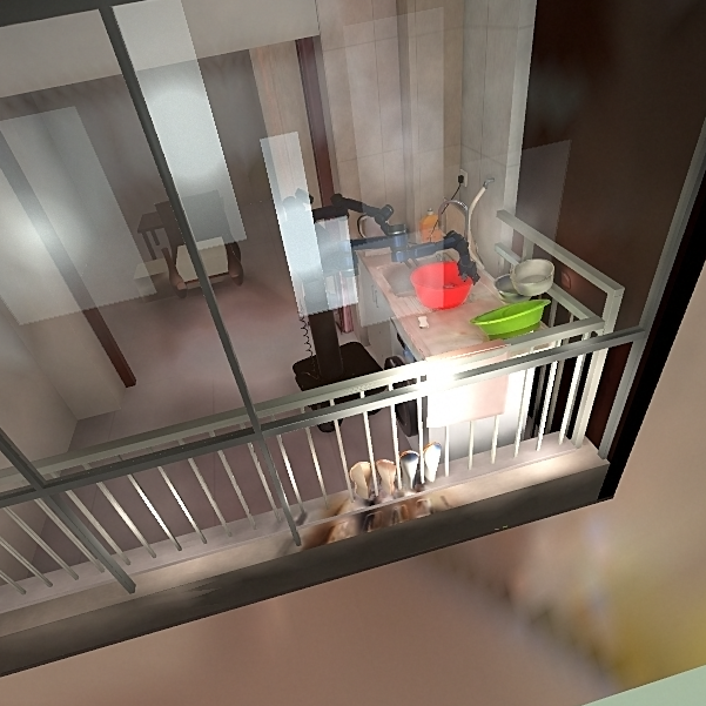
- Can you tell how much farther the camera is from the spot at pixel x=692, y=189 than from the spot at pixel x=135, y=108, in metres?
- 0.53 m
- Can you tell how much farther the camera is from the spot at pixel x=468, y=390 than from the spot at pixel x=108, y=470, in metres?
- 0.39 m
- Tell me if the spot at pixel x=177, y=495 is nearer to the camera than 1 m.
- no
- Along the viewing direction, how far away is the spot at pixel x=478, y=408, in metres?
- 2.09 m
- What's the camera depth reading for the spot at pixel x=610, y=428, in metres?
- 2.26 m
